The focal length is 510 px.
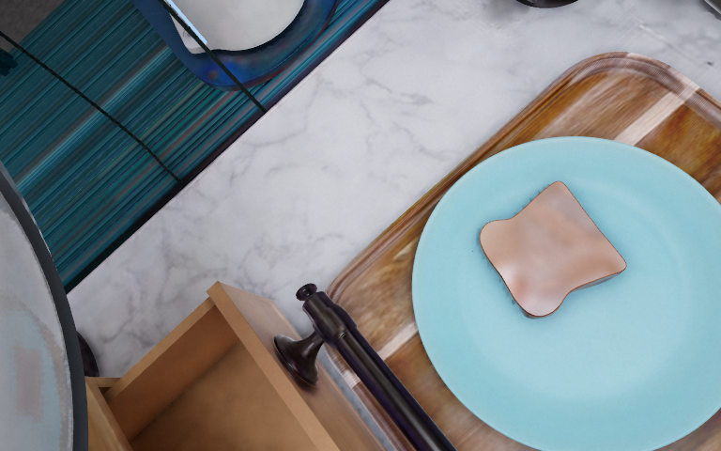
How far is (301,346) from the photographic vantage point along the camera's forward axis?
391 millimetres

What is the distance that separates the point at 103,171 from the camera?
2.029ft

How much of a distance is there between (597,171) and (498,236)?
0.330 ft

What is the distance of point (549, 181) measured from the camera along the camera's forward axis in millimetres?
446

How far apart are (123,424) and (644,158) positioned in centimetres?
48.9

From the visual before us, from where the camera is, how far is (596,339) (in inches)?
15.99

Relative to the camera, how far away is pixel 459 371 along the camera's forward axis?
1.355ft

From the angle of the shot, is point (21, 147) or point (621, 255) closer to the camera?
point (621, 255)

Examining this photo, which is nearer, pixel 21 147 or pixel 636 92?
pixel 636 92

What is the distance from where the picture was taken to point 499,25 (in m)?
0.521

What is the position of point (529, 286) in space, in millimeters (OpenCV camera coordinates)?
(136, 49, 414)

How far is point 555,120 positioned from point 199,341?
1.199 feet

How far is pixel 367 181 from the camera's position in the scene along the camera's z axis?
514 millimetres

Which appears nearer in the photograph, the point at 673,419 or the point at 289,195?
the point at 673,419

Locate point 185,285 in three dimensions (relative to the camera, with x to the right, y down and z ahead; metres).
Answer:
(-0.184, 0.063, 0.537)

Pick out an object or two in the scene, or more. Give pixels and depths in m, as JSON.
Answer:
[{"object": "toast", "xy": [538, 268], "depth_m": 0.416}]

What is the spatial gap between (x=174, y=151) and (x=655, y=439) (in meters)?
0.543

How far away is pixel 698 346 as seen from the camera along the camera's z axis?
0.383m
